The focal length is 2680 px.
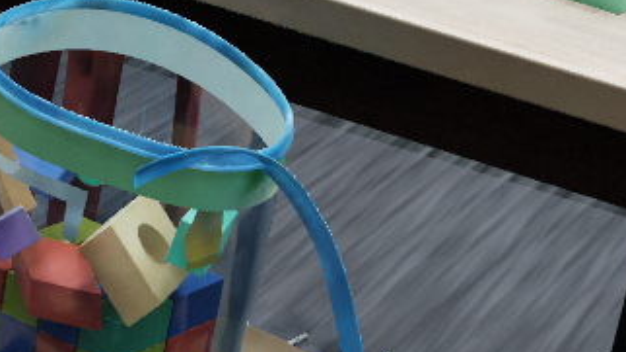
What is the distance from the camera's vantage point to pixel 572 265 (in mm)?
4602

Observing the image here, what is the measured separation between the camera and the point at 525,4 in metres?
2.386

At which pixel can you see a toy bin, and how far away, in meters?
(170, 199), 2.041 meters

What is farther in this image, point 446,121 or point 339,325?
point 446,121

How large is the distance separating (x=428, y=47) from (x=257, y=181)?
10.48 inches

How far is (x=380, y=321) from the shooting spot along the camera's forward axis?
4.210m

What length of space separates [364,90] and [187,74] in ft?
0.510

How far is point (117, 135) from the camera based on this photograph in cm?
203.3

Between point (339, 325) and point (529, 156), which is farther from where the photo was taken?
point (529, 156)

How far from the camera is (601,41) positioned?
91.49 inches

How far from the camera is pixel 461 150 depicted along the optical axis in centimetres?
230.0

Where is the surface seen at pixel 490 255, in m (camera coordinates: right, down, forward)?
(0.304, 0.136, 4.571)

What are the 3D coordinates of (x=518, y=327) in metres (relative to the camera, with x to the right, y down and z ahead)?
(0.329, 0.244, 4.295)

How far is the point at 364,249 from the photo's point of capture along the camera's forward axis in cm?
448.5

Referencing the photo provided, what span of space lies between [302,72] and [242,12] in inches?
2.97

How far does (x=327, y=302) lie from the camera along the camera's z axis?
424.4cm

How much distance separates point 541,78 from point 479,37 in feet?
0.220
